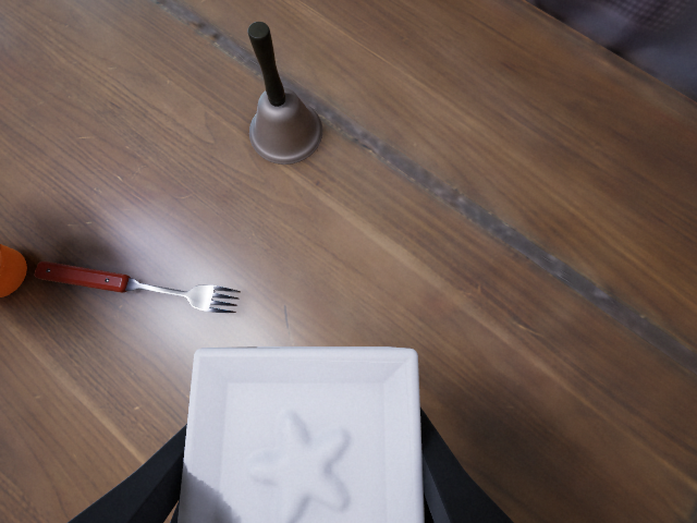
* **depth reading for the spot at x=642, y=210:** 36 cm
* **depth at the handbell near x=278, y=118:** 33 cm
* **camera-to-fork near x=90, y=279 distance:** 33 cm
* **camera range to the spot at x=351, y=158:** 37 cm
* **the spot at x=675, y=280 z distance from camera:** 34 cm
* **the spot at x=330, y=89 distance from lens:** 39 cm
